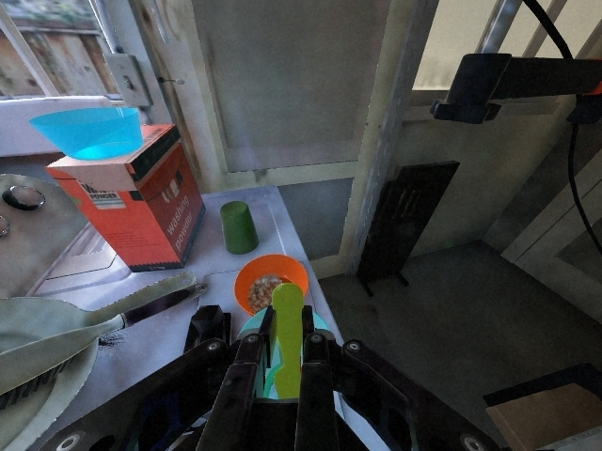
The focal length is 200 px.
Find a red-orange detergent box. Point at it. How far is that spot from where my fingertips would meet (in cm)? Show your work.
Where the fingertips would meet: pixel (289, 318), depth ≈ 14.9 cm
Red-orange detergent box: pixel (166, 214), depth ≈ 36.1 cm
Ahead = object depth - fingertip depth = 36.1 - 14.9 = 21.2 cm
Right of the fingertips ≈ -23.7 cm
Down from the fingertips ≈ -8.9 cm
Straight-line distance = √(ahead² + right² + down²) = √(21.2² + (-23.7)² + (-8.9)²) = 33.0 cm
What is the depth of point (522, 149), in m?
1.239
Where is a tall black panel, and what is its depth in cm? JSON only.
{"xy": [426, 190], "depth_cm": 102.8}
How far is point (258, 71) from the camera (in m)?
0.636
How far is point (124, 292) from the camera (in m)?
0.365
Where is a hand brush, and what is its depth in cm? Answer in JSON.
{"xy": [23, 367], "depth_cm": 20.4}
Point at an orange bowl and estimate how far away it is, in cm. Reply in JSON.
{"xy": [251, 274], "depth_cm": 36.3}
